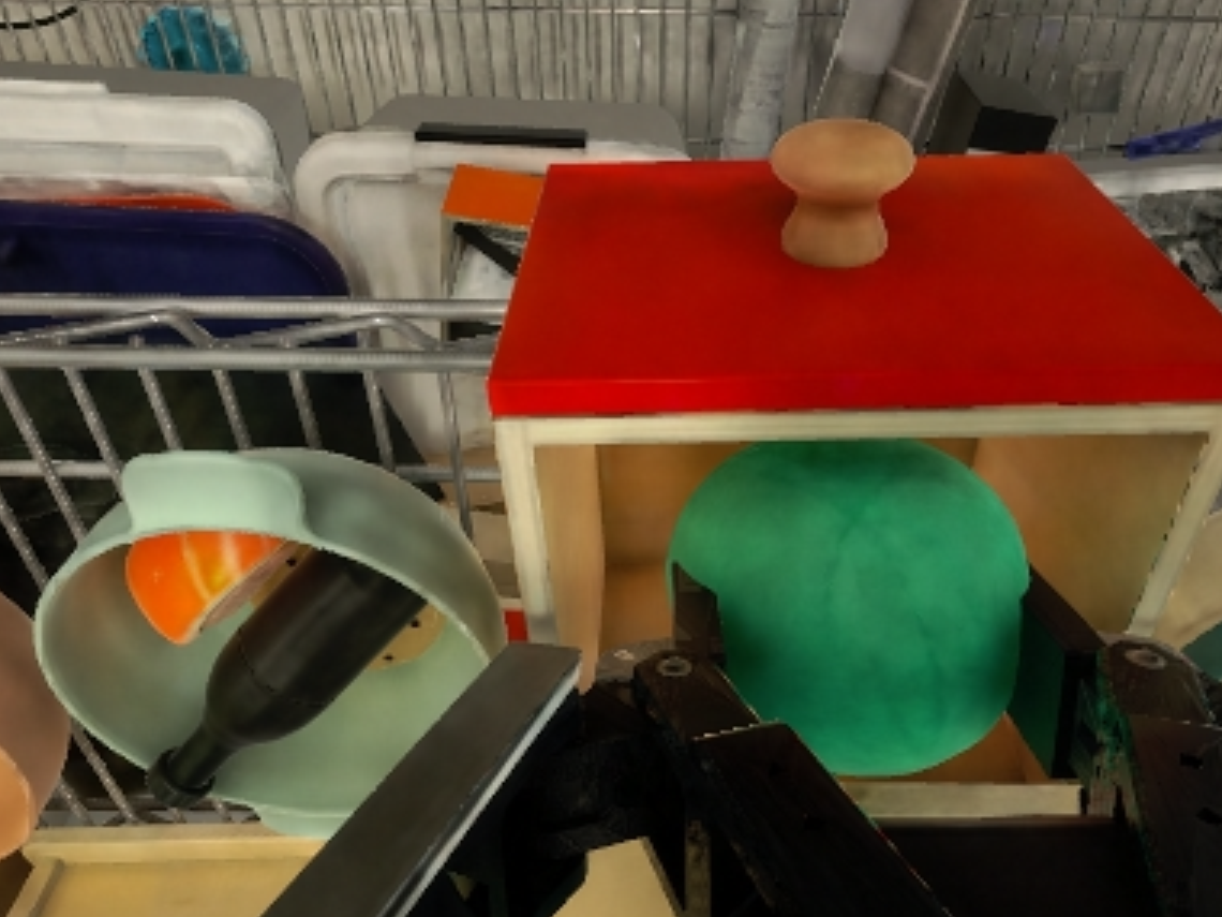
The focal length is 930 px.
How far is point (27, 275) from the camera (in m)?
0.617
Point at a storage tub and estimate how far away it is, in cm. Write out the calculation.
Position in the image: (422, 107)
Opposite edges: (373, 115), (677, 128)
Apparent size = sqrt((677 - 373)^2 + (128 - 115)^2) = 304 px
Actual size: about 23.1 cm
Depth = focal length * actual size / apparent size = 930 * 23.1 / 304 = 70.7 cm
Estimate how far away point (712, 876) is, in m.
0.101
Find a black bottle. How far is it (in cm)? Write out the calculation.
Position in the image: (342, 609)
Opposite edges: (230, 637), (313, 720)
Apparent size = sqrt((313 - 230)^2 + (720 - 637)^2) = 117 px
Actual size: about 3.1 cm
Depth = focal length * actual size / apparent size = 930 * 3.1 / 117 = 24.6 cm
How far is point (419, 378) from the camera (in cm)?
75.1
